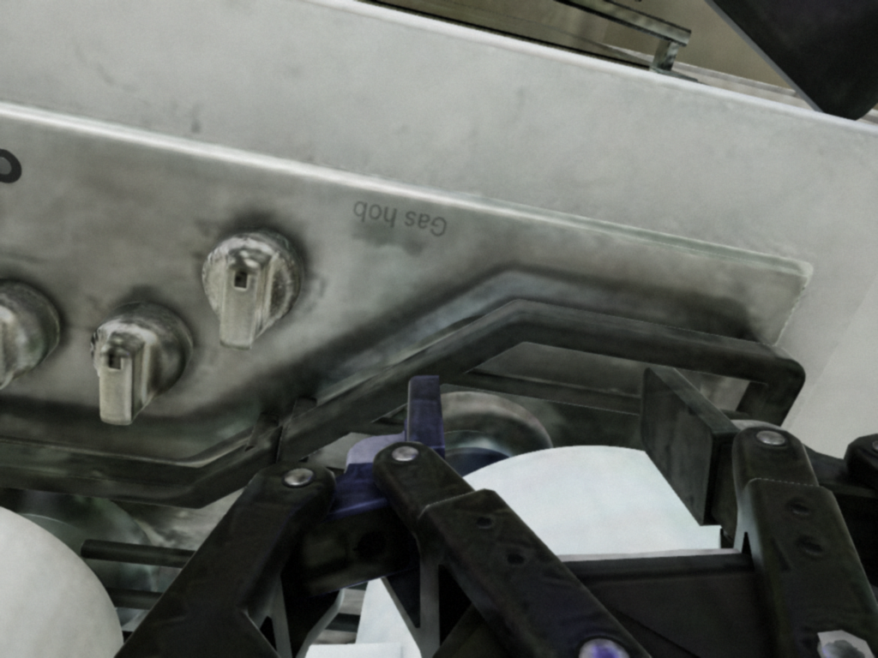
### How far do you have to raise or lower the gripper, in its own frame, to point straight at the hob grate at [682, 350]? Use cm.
down by 3.9 cm

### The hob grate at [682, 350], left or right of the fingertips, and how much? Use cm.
right by 9.4 cm

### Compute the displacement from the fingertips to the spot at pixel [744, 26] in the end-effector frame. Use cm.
right by 21.0 cm / up by 11.7 cm / forward by 35.0 cm

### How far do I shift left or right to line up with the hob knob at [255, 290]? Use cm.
left by 9.5 cm

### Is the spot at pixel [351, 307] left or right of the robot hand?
left

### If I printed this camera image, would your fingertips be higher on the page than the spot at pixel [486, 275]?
no

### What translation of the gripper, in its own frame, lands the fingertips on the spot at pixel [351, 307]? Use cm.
left by 6.0 cm / down by 2.7 cm / forward by 16.6 cm

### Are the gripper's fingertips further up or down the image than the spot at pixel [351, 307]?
down

